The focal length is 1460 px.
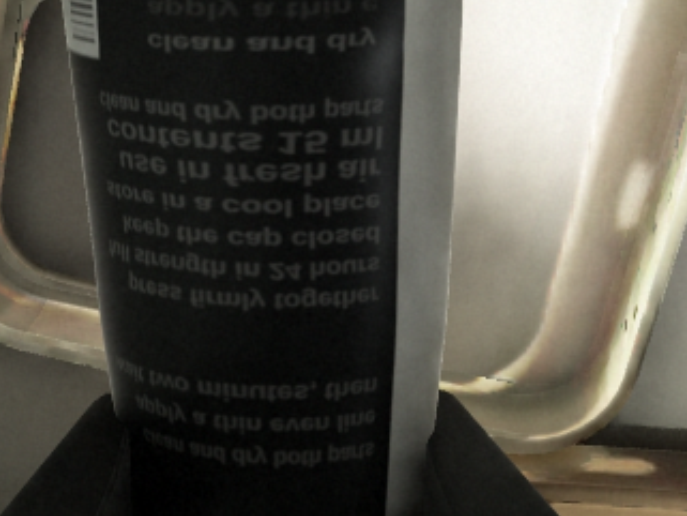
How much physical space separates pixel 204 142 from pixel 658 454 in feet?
0.335

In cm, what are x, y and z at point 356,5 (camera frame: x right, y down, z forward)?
(0.1, -1.6, 8.9)

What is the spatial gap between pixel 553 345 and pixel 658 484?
0.020 metres

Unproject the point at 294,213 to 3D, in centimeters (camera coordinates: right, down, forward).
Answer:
(-0.3, -0.3, 9.3)

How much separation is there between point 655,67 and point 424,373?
0.249ft

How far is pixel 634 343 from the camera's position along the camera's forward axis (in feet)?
0.534

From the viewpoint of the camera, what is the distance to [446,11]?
92 millimetres

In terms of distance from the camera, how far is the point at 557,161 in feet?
0.551

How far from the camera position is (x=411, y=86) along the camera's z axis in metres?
0.092

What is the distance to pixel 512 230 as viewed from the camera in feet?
0.561

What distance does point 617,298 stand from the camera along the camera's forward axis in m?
0.173

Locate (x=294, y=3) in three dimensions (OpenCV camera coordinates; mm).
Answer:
(-3, -16, 89)

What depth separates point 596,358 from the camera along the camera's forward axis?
0.175 meters

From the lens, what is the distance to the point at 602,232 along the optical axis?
170mm

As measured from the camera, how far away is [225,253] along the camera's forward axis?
9.5 centimetres

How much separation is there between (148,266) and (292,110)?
0.016 m
